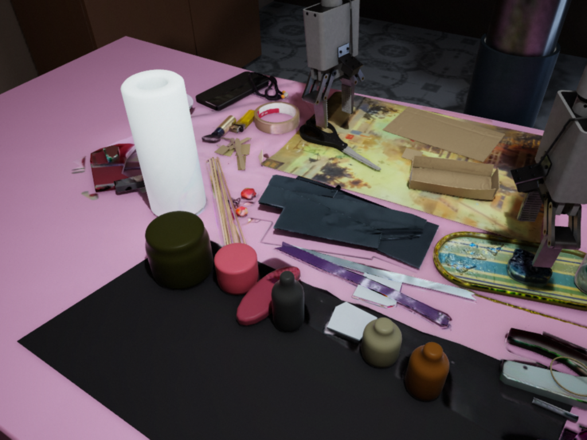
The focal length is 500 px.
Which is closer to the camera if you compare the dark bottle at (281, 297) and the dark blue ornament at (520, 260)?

the dark bottle

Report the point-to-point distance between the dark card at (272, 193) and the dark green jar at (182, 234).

roughly 19.8 cm

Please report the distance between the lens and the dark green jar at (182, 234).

roughly 66.1 cm

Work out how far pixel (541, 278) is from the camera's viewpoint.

roughly 67.4 cm

